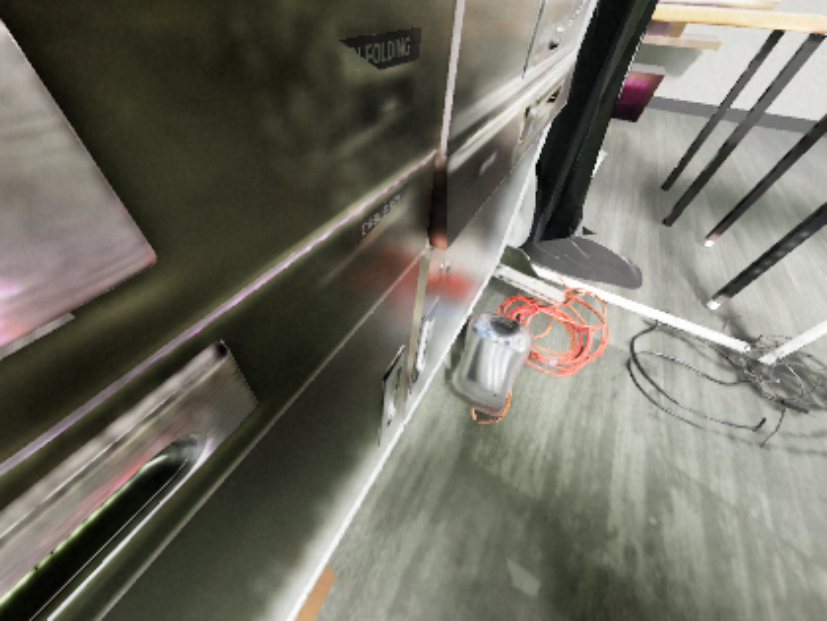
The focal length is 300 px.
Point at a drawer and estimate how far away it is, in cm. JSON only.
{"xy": [89, 482], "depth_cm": 8.4}
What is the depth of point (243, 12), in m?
0.076
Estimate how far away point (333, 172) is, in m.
0.127
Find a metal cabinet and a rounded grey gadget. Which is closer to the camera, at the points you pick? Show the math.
Metal cabinet: pixel (294, 511), depth ~ 25.7 cm
Rounded grey gadget: pixel (503, 342), depth ~ 83.1 cm
Compare the depths: 25.7 < 83.1
Answer: metal cabinet
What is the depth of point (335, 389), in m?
0.227
